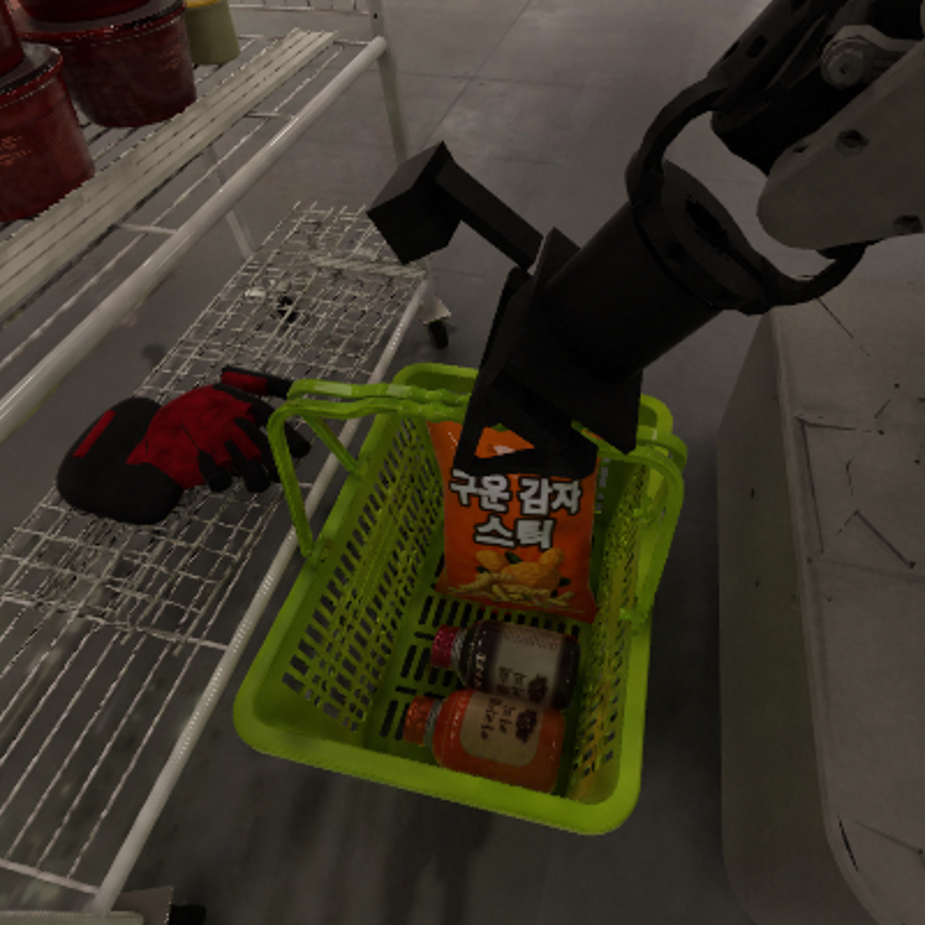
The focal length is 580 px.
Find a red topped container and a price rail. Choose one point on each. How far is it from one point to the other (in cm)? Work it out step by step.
Red topped container: at (507, 657), depth ≈ 49.8 cm
Price rail: at (156, 160), depth ≈ 39.6 cm
Offset across the image ≈ 44.2 cm
Depth offset = 49.8 - 39.6 = 10.2 cm
Total distance = √(offset across the image² + depth offset²) = √(44.2² + 10.2²) = 45.4 cm
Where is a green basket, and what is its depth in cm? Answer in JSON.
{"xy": [422, 401], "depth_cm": 33.6}
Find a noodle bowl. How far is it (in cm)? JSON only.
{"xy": [21, 158], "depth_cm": 33.5}
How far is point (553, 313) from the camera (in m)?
0.241
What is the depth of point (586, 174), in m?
1.150
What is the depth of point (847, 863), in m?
0.265
